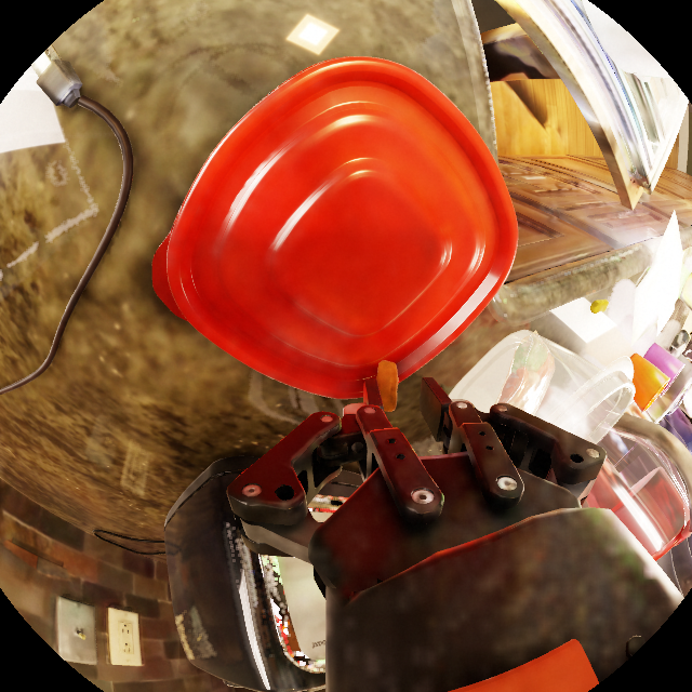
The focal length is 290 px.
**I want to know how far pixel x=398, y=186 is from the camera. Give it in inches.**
4.1 inches

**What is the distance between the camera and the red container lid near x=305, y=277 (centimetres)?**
12.2 centimetres

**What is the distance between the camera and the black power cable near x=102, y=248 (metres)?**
0.091 metres

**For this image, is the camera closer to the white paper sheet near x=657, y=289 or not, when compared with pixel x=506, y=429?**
No

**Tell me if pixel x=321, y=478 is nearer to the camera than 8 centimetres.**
No

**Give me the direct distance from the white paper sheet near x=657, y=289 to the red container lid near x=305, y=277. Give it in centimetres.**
46.0 centimetres

